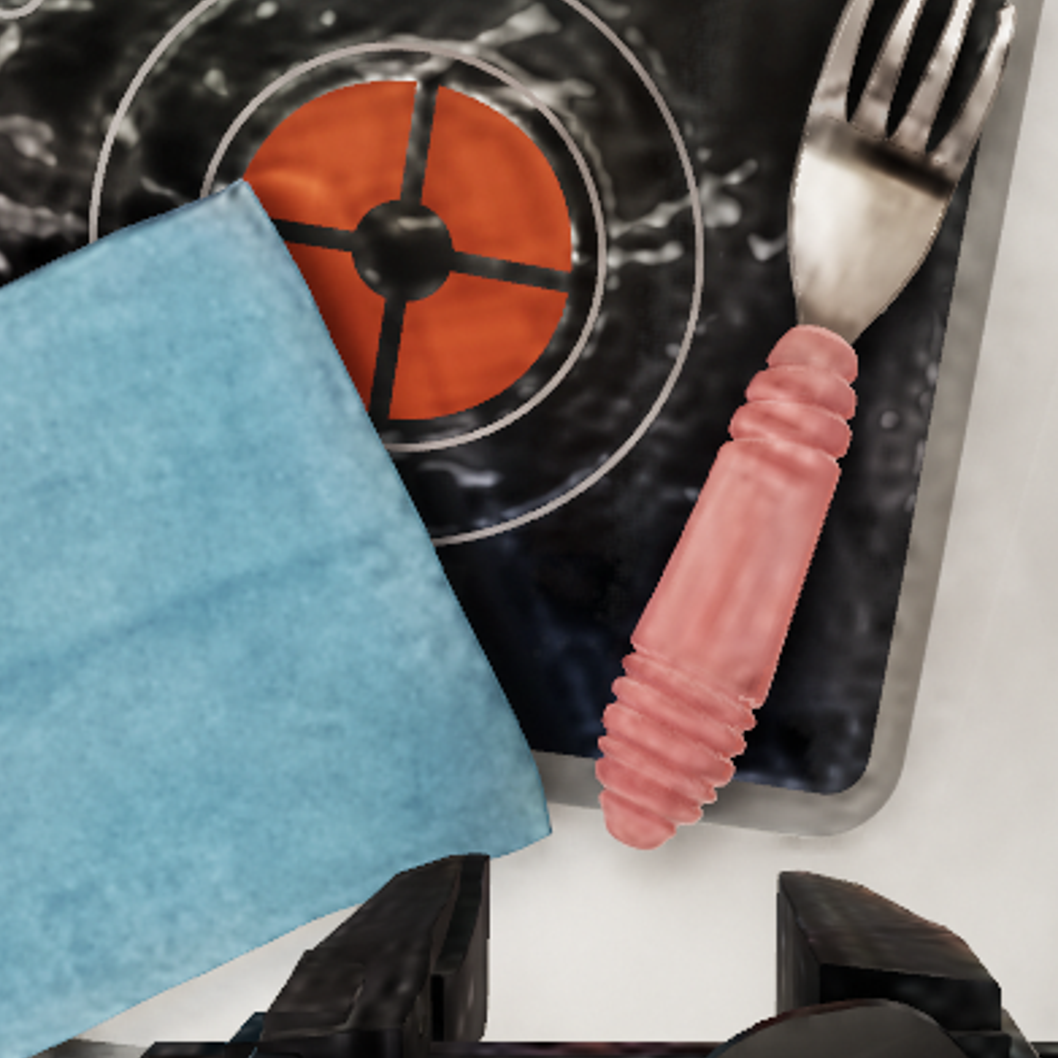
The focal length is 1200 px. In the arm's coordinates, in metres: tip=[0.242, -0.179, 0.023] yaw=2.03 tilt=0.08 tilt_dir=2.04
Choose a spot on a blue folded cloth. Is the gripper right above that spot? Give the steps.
Blue folded cloth: pixel (4, 813)
Where the gripper would land: (618, 861)
Gap right in the picture: about -0.091 m
Gap up in the picture: about 0.014 m
Picture right, in the arm's axes = (cos(yaw), sin(yaw)) = (cos(2.03), sin(2.03)) = (-0.443, 0.896)
Picture up, in the arm's axes = (-sin(yaw), cos(yaw)) = (-0.896, -0.443)
Move = gap right * picture right + gap up * picture up = -0.091 * (-0.443, 0.896) + 0.014 * (-0.896, -0.443) = (0.028, -0.088) m
New position = tip + move = (0.242, -0.179) + (0.028, -0.088) = (0.270, -0.267) m
Length of the move = sqrt(0.028^2 + (-0.088)^2) = 0.092 m
Lined up (within 0.02 m)? 0.092 >= 0.02, so no
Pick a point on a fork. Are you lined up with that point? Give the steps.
Fork: pixel (710, 588)
Where the gripper would land: (618, 861)
Gap right in the picture: about 0.012 m
Gap up in the picture: about 0.047 m
Picture right, in the arm's axes = (cos(yaw), sin(yaw)) = (cos(2.03), sin(2.03)) = (-0.443, 0.896)
Picture up, in the arm's axes = (-sin(yaw), cos(yaw)) = (-0.896, -0.443)
Move = gap right * picture right + gap up * picture up = 0.012 * (-0.443, 0.896) + 0.047 * (-0.896, -0.443) = (-0.047, -0.010) m
New position = tip + move = (0.242, -0.179) + (-0.047, -0.010) = (0.195, -0.189) m
Length of the move = sqrt((-0.047)^2 + (-0.010)^2) = 0.048 m
Lined up (within 0.02 m)? 0.048 >= 0.02, so no
